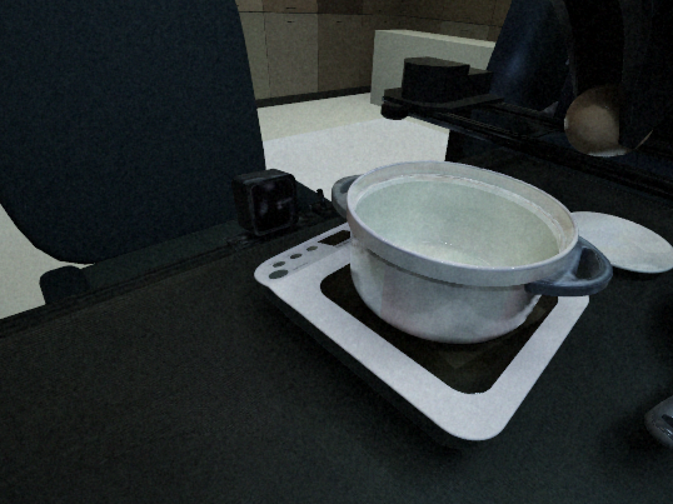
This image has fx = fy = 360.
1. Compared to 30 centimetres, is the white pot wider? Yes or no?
no
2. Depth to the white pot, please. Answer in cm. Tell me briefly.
The distance between the lens and the white pot is 23.9 centimetres.
